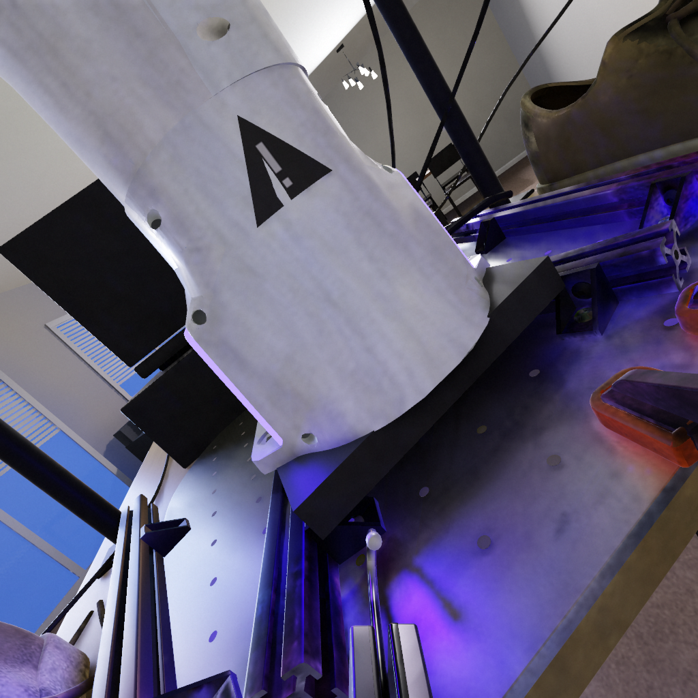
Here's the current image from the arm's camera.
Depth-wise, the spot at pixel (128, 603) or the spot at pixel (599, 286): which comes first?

The spot at pixel (599, 286).

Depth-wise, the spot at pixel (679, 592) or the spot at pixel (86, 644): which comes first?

The spot at pixel (86, 644).

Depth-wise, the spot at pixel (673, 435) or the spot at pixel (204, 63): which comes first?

The spot at pixel (673, 435).

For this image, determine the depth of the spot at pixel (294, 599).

132 millimetres.

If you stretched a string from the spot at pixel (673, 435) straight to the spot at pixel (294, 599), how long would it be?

133 millimetres.

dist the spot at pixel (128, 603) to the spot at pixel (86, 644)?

118 millimetres.

